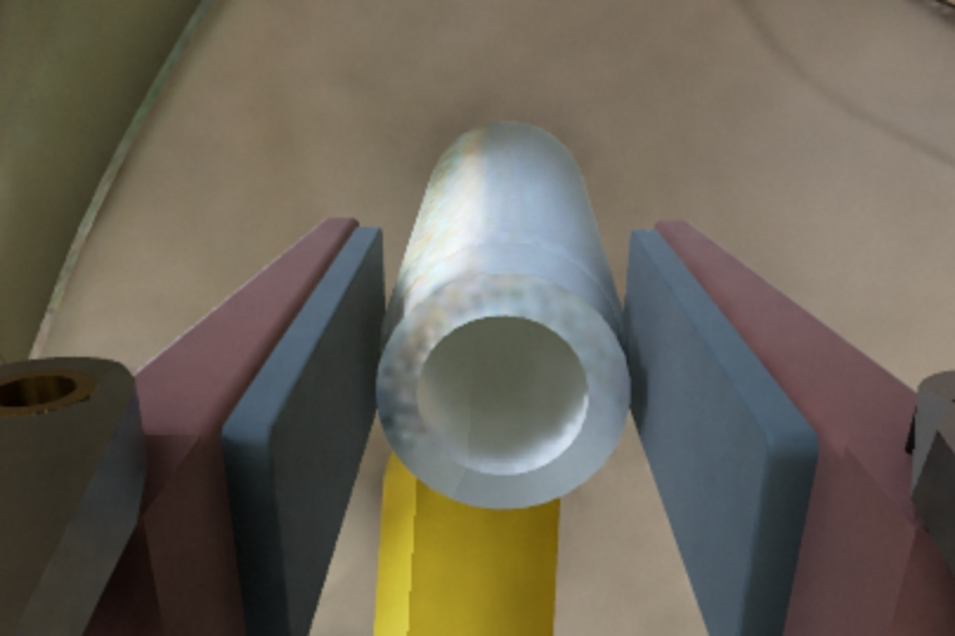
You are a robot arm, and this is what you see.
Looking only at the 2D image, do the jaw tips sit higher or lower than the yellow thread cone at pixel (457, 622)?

higher

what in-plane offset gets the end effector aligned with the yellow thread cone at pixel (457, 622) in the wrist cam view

0.8cm to the left, 7.7cm down

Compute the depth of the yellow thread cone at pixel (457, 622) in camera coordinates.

17.5cm

